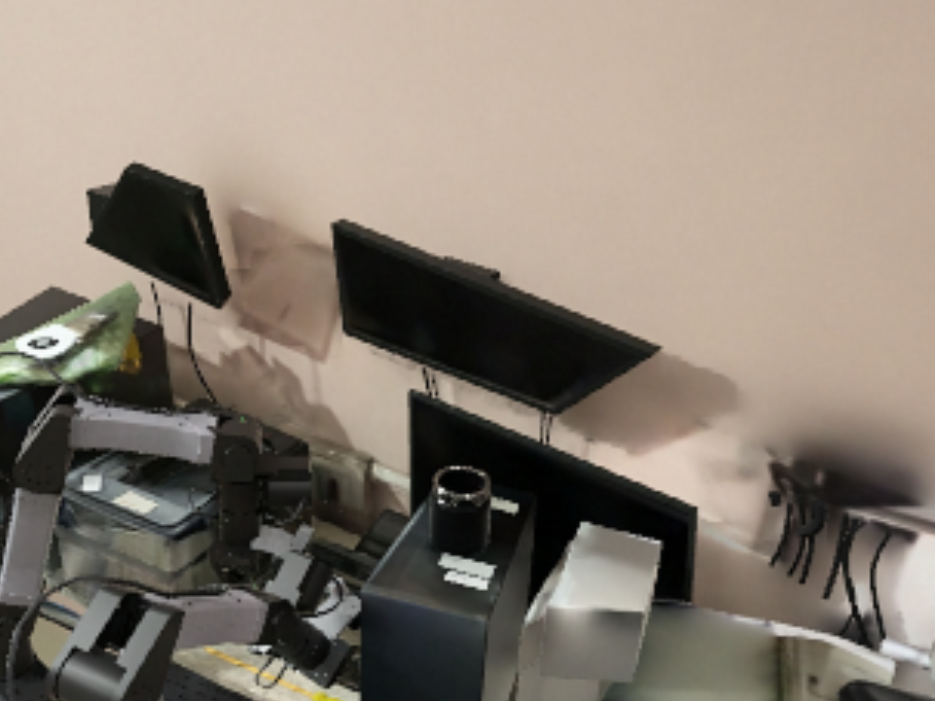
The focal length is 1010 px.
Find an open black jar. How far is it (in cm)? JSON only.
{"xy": [455, 511], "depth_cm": 125.8}
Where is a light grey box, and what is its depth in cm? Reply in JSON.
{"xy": [597, 637], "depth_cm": 122.9}
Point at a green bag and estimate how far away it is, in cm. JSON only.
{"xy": [124, 301], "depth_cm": 176.2}
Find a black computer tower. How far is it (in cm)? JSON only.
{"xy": [439, 643], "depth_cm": 122.0}
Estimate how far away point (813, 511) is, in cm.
139.7
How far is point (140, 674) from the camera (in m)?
0.989
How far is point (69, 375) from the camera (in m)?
1.586
